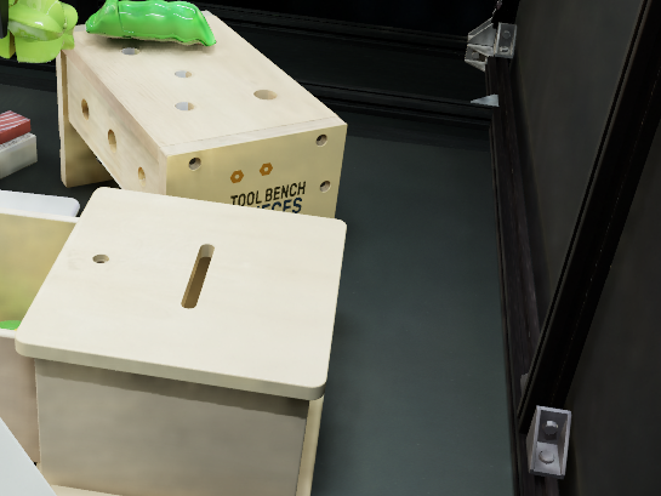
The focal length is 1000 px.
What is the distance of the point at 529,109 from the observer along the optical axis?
2.971ft

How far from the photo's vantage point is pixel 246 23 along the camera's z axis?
1112 mm

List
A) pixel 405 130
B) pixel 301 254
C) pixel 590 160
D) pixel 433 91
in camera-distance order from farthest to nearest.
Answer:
pixel 433 91 > pixel 405 130 > pixel 590 160 > pixel 301 254

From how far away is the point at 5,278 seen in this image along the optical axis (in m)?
0.604

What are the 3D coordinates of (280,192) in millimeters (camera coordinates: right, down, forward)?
(-33, -36, 653)

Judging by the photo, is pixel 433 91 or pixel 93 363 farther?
pixel 433 91

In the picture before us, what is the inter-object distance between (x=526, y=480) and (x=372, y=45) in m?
0.654

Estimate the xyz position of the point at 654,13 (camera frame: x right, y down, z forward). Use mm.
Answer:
(141, -102, 452)

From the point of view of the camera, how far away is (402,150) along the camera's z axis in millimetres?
911

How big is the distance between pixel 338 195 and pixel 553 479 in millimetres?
341

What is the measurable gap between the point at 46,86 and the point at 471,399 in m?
0.534

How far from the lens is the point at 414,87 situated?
1034mm

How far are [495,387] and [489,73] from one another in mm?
476

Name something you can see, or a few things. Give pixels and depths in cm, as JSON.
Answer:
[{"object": "light green toy vegetable", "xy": [32, 27], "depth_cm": 59.7}, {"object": "wooden box", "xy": [208, 417], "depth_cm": 48.8}]

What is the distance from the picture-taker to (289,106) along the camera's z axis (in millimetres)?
664

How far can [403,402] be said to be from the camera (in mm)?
629

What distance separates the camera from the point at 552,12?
864 millimetres
